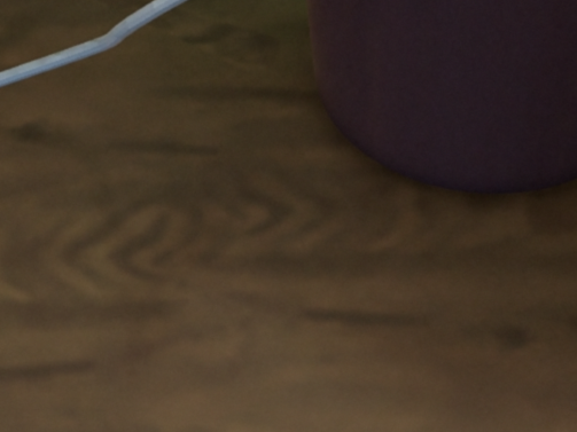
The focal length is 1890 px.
1. Under 1200 mm from the camera, point (439, 22)?
yes
2. Seen from the camera, which is farther off, point (44, 95) or point (162, 410)?
point (44, 95)
3. Depth estimate for point (546, 80), please.
804 mm
4. So how far away from us is point (462, 363) in this picture?
807 mm
5. From this vantage point, how far off is point (229, 196)?
869 mm
